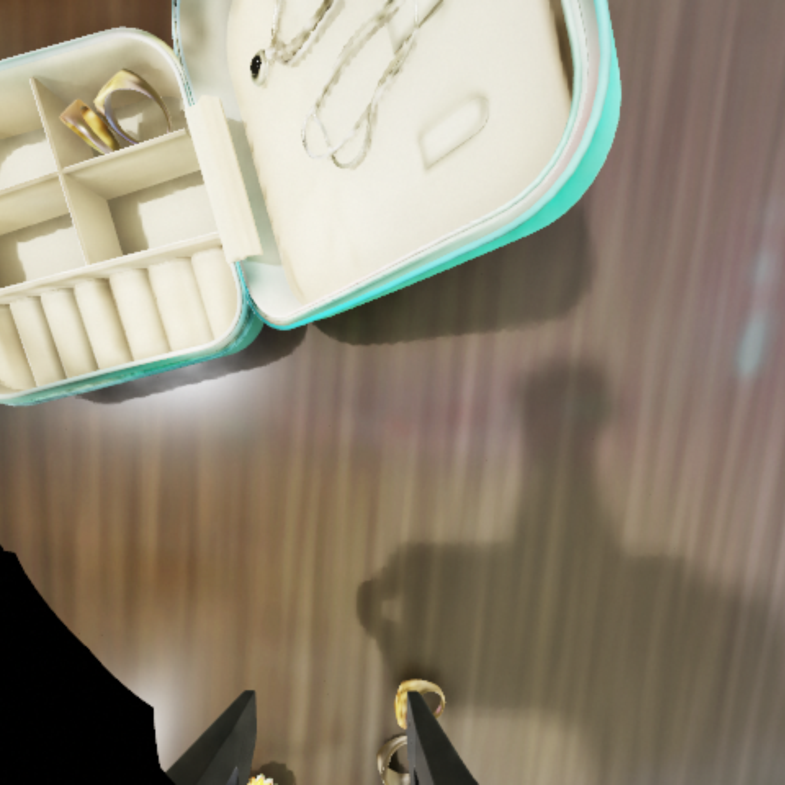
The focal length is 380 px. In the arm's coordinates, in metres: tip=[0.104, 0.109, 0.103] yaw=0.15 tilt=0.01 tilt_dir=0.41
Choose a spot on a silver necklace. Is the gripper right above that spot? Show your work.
Silver necklace: at (259, 59)
Going straight down, the gripper lands at: (341, 586)
Gap right in the image: about -0.020 m
Gap up in the image: about 0.176 m
Image right, in the arm's axes = (cos(yaw), sin(yaw)) = (cos(0.15), sin(0.15)) = (0.989, 0.149)
Image up, in the arm's axes = (-sin(yaw), cos(yaw)) = (-0.149, 0.989)
Move = gap right * image right + gap up * image up = -0.020 * (0.989, 0.149) + 0.176 * (-0.149, 0.989) = (-0.046, 0.171) m
Target = tip + move = (0.104, 0.109) + (-0.046, 0.171) = (0.058, 0.280) m
Distance to move = sqrt((-0.046)^2 + 0.171^2) = 0.177 m
Lined up (within 0.02 m)? 0.177 >= 0.02, so no
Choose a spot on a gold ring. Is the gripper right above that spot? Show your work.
Gold ring: at (103, 105)
Going straight down, the gripper lands at: (341, 586)
Gap right in the image: about -0.072 m
Gap up in the image: about 0.172 m
Image right, in the arm's axes = (cos(yaw), sin(yaw)) = (cos(0.15), sin(0.15)) = (0.989, 0.149)
Image up, in the arm's axes = (-sin(yaw), cos(yaw)) = (-0.149, 0.989)
Move = gap right * image right + gap up * image up = -0.072 * (0.989, 0.149) + 0.172 * (-0.149, 0.989) = (-0.097, 0.159) m
Target = tip + move = (0.104, 0.109) + (-0.097, 0.159) = (0.007, 0.268) m
Distance to move = sqrt((-0.097)^2 + 0.159^2) = 0.186 m
Lined up (within 0.02 m)? 0.186 >= 0.02, so no
